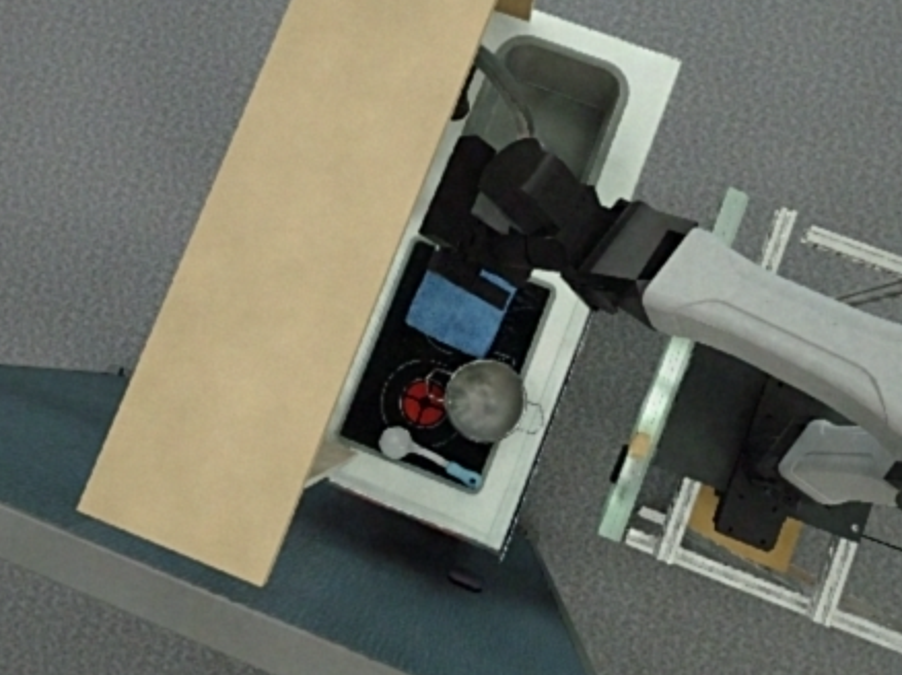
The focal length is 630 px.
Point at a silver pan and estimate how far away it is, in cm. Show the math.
Position in the image: (501, 396)
Endpoints: (475, 360), (493, 442)
Size in the image = √((493 - 475)² + (442 - 360)²) = 84 px
Actual size ≈ 9.9 cm
Depth = focal length × actual size / size in the image = 630 × 9.9 / 84 = 74.2 cm
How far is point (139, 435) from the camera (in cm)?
35.2
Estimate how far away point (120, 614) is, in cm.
140.3
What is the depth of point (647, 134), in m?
0.797
